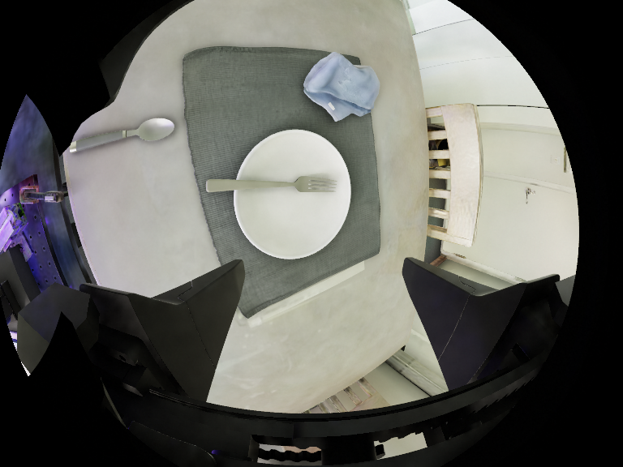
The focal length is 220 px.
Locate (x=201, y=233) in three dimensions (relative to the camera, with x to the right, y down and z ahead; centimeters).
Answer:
(-15.6, -0.1, 28.4)

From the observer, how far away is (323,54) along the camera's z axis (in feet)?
0.968

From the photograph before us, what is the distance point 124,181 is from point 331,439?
0.326m

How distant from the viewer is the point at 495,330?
0.154ft

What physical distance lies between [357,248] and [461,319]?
38.1 centimetres

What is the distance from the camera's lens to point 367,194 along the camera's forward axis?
42.0 centimetres

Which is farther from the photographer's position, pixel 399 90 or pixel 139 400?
pixel 399 90

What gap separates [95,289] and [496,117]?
187.5 centimetres

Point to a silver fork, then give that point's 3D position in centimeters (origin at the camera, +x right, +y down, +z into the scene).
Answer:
(221, 185), at (-11.2, -6.0, 25.2)

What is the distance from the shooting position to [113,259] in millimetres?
219

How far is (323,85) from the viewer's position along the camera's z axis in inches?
11.04

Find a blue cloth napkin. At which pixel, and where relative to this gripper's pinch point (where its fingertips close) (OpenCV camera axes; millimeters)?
(350, 93), offset (57, -253, 198)

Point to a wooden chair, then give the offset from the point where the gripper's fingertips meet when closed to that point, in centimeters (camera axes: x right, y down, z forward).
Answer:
[463, 233], offset (45.9, -2.0, 44.6)

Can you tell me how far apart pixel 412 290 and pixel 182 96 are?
1.086 ft

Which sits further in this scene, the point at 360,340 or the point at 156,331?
the point at 360,340

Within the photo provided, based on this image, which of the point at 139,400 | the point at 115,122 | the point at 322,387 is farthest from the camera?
the point at 322,387

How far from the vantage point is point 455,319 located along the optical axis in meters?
0.067

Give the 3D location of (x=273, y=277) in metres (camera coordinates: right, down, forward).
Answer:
(-0.063, 0.074, 0.359)

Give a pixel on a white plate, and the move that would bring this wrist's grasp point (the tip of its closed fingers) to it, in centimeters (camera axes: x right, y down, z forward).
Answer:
(312, 213), offset (-0.5, -5.1, 24.5)

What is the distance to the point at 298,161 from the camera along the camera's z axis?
0.322 metres

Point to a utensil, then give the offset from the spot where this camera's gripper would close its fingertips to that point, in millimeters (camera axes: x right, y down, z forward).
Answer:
[158,127], offset (-206, -156, 100)

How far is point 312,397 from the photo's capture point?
530 millimetres
